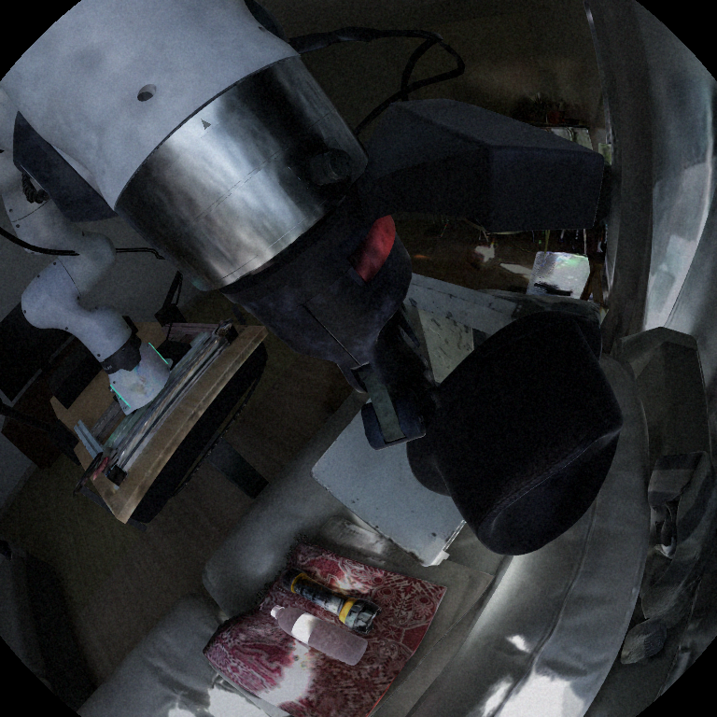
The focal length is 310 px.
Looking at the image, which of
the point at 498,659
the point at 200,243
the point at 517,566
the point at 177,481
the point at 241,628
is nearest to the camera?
the point at 200,243

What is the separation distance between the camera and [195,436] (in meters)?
0.663

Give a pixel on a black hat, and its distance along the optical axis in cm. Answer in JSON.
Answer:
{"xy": [512, 419], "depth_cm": 18.6}

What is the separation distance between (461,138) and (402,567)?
2.146ft

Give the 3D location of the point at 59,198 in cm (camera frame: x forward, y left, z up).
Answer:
(7.7, 12.9, 6.9)

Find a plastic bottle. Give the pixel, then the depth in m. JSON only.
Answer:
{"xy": [293, 624], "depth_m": 0.424}

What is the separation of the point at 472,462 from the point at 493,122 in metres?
0.206

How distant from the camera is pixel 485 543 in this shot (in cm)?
20.6

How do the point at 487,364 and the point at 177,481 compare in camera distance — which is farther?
the point at 177,481

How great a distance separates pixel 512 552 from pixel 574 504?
0.073 meters

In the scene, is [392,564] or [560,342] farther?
[392,564]

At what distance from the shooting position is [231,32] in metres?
0.046

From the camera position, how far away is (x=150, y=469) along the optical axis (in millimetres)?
525

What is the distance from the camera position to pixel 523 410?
0.182m

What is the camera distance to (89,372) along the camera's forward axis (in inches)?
36.96

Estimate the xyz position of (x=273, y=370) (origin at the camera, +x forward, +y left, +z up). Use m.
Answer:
(2.012, 0.565, -0.077)

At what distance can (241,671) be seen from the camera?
33.0 centimetres

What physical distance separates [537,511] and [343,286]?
250mm

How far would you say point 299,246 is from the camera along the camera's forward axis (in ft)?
0.316
